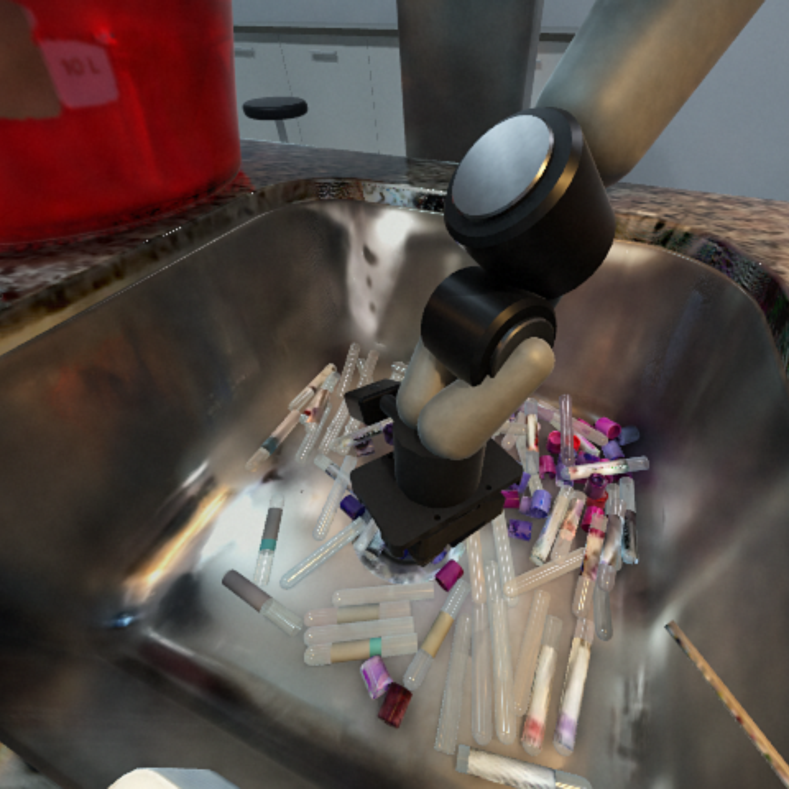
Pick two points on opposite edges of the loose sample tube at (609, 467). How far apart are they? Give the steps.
True size: about 8.0 cm
Edge pixels: (560, 474), (649, 462)
Size in the image = sqrt((649 - 560)^2 + (474 - 462)^2) = 90 px
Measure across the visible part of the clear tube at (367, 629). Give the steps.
True size: about 7.7 cm
Edge pixels: (304, 637), (413, 624)
Size in the image = sqrt((413 - 304)^2 + (637 - 624)^2) = 110 px
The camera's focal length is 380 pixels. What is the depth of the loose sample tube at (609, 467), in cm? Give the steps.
Depth = focal length * true size / size in the image = 380 * 8.0 / 90 = 33.8 cm
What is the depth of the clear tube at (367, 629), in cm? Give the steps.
Depth = focal length * true size / size in the image = 380 * 7.7 / 110 = 26.6 cm
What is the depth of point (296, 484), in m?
0.365
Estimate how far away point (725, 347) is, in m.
0.262
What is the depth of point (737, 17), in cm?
14.7
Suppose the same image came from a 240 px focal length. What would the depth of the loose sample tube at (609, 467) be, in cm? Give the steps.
Depth = focal length * true size / size in the image = 240 * 8.0 / 90 = 21.3 cm
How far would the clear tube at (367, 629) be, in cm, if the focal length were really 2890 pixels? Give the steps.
Depth = focal length * true size / size in the image = 2890 * 7.7 / 110 = 202.3 cm
